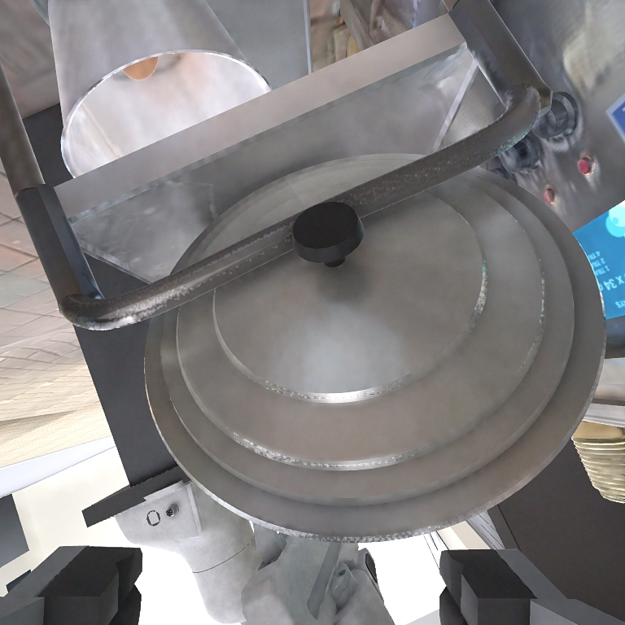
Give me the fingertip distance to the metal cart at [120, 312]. 18 cm
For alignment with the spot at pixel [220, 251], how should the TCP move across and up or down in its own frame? 4 cm to the left, 9 cm up
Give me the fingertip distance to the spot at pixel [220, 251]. 18 cm
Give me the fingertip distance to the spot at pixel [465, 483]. 12 cm
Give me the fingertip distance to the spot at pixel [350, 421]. 11 cm
